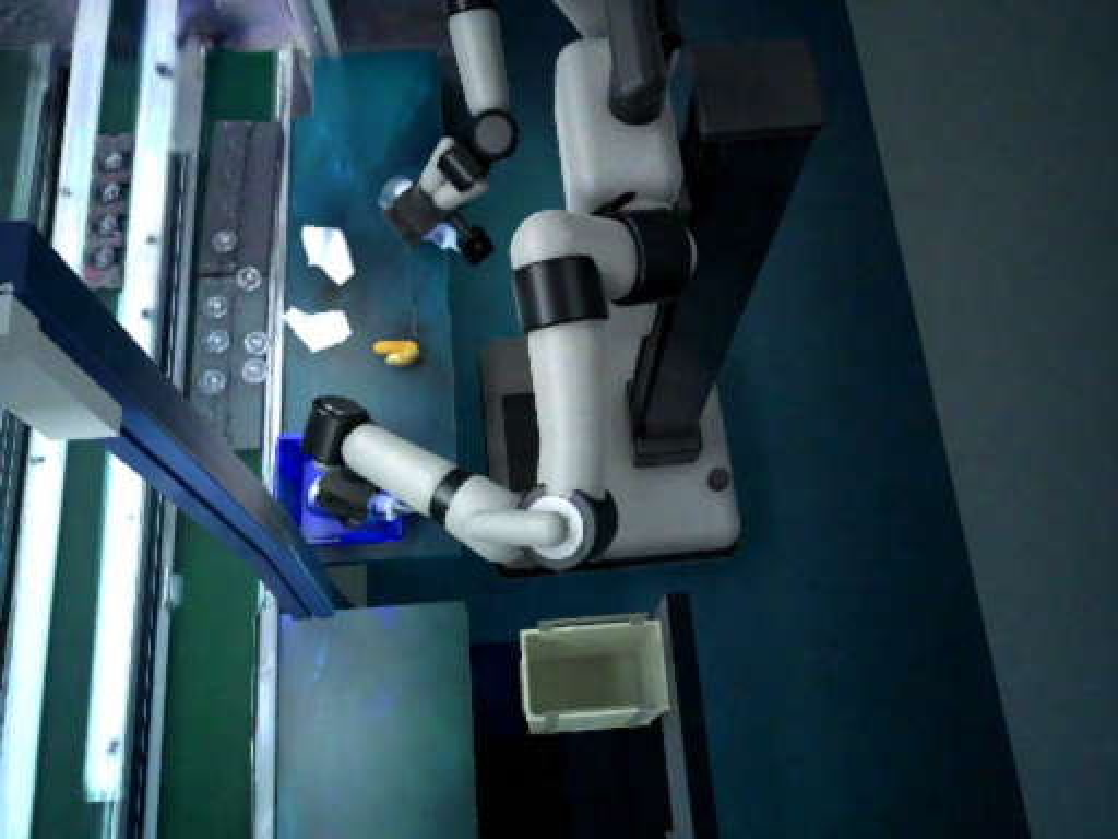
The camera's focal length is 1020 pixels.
<question>I need the actual distance from the white wipe at [313, 331] to the beige open-top container at [610, 684], not the on-screen one. Roughly is fine. Reply in plain English.</question>
<answer>My estimate is 0.7 meters.</answer>
<question>How far does the camera sit from the beige open-top container? Roughly is fine. Reply in plain English.</question>
<answer>About 1.6 meters from the camera.</answer>
<question>width check, the white tissue at [319, 241] vs 0.087 meters: is it wider
True or false?</question>
<answer>false</answer>
